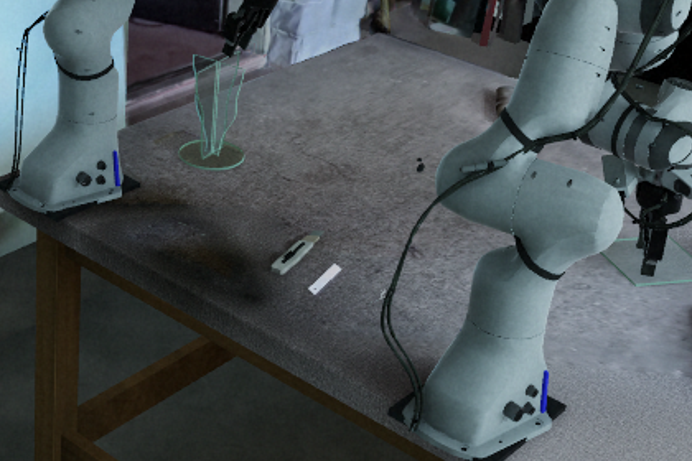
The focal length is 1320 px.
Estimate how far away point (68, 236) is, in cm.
234.2
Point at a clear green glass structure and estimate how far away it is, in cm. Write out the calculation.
Position in the image: (208, 150)
Opposite edges: (210, 169), (212, 59)
Size in the image = √((212 - 210)² + (169 - 59)²) = 110 px
True size ≈ 21.5 cm
Depth = focal length × true size / size in the image = 1320 × 21.5 / 110 = 258.0 cm
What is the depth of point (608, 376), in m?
2.004
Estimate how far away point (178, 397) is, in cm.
319.4
